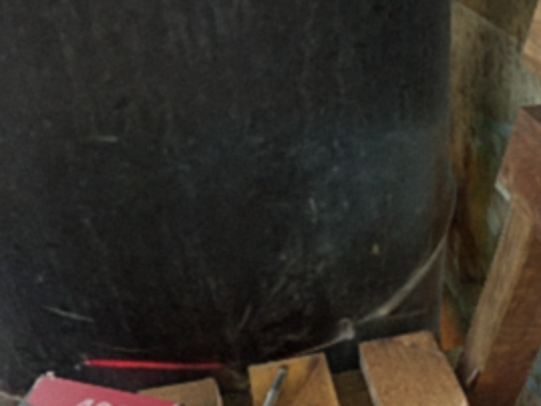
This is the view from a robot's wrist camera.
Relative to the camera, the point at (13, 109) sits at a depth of thirty-two centimetres.
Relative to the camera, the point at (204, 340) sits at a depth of forty-two centimetres.
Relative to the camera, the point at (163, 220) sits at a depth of thirty-six centimetres.
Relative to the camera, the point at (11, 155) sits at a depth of thirty-three centimetres.
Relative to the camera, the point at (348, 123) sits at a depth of thirty-nine centimetres.
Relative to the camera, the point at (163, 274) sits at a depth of thirty-eight centimetres.
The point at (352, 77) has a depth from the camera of thirty-eight centimetres.
